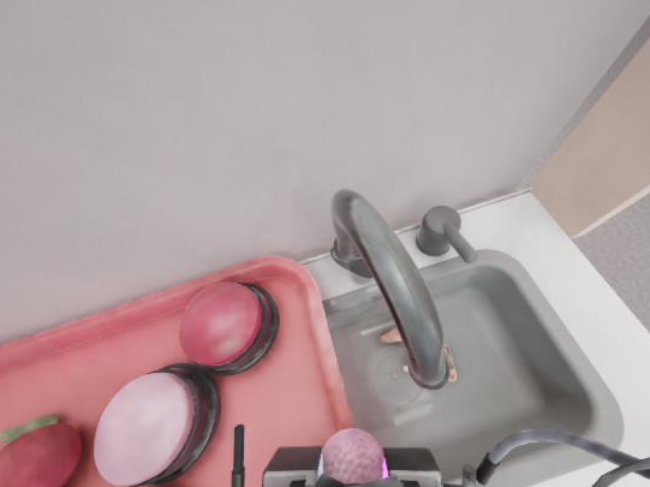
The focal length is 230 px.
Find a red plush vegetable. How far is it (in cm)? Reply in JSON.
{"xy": [10, 485], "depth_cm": 15.9}
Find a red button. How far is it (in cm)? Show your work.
Pixel: (245, 330)
Edge pixels: (197, 294), (262, 359)
Size in the image = √((262 − 197)² + (359 − 294)²) = 92 px
Actual size ≈ 8.4 cm
Distance from the camera = focal length × actual size ÷ size in the image = 230 × 8.4 ÷ 92 = 21.0 cm
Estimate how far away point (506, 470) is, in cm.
16.9
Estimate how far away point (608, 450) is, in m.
0.07
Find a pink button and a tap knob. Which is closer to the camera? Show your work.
Pink button: pixel (161, 429), depth ≈ 16.7 cm
Tap knob: pixel (439, 242), depth ≈ 21.9 cm
Depths: 16.7 < 21.9
Closer to the camera: pink button
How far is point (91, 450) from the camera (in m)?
0.20
